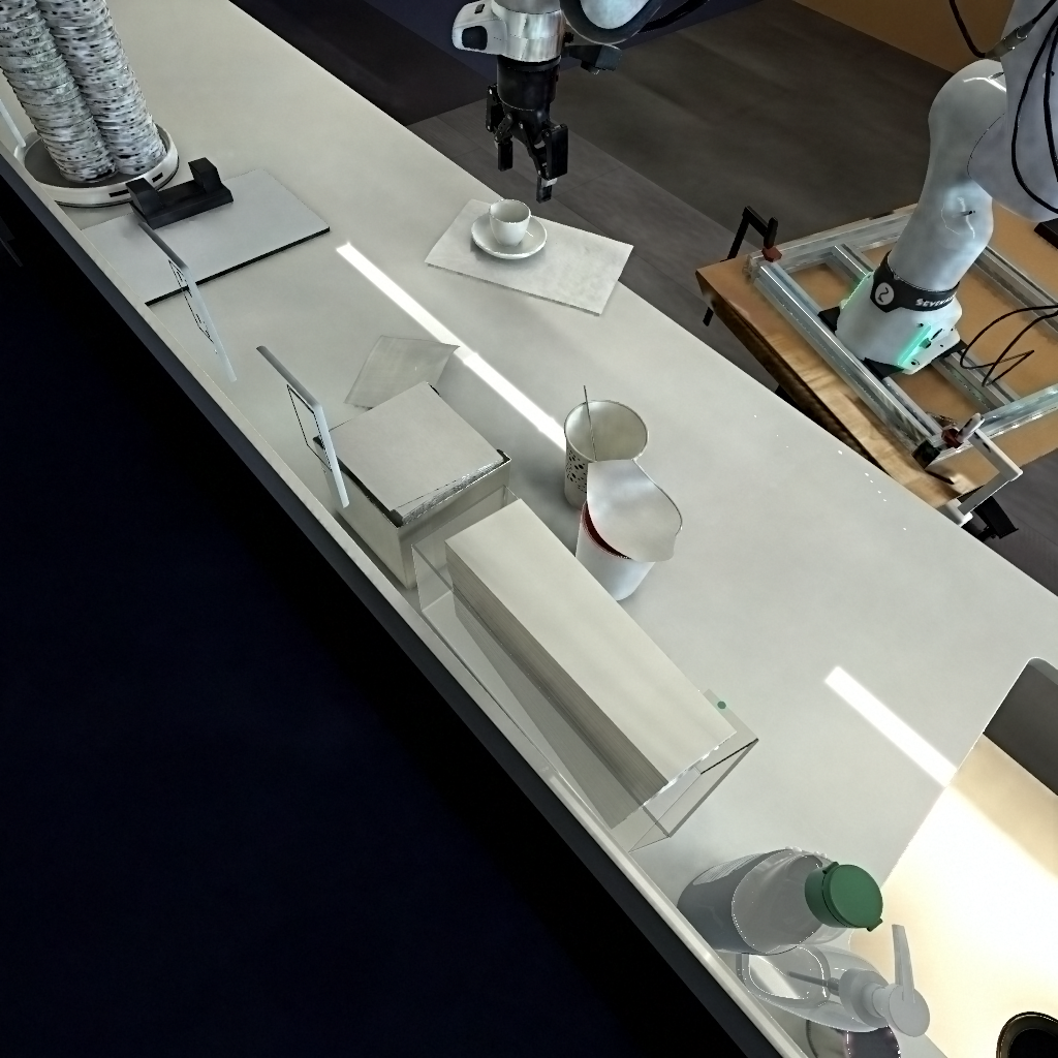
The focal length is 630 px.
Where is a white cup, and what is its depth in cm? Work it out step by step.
Position in the image: (507, 235)
Opposite edges: (509, 199), (509, 246)
Size in the image = 246 - 199 = 47 px
Physical size ≈ 7.0 cm
Depth = focal length · physical size / size in the image = 630 · 7.0 / 47 = 93.8 cm
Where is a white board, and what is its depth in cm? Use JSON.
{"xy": [274, 214], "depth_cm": 98.0}
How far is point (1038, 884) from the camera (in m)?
0.728
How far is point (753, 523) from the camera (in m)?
0.754
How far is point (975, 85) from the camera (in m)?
0.811
